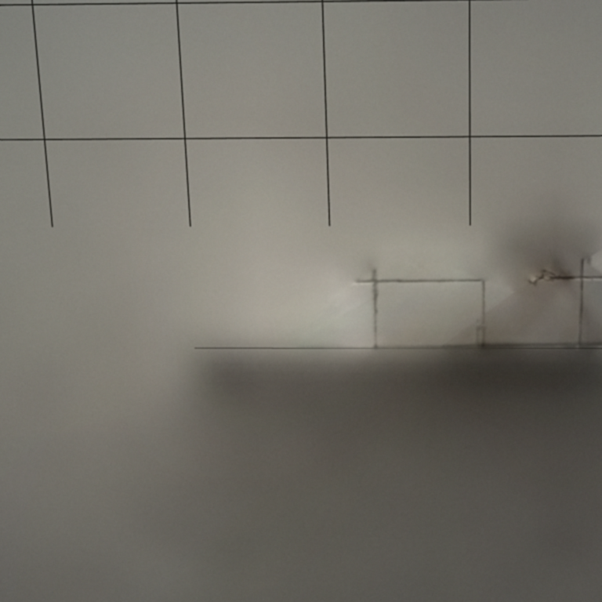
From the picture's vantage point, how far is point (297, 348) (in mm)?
4244

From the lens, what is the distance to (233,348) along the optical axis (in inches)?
167.44

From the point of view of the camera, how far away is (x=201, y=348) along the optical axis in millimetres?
4258

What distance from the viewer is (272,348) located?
13.936 feet

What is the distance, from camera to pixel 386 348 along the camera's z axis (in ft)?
13.88
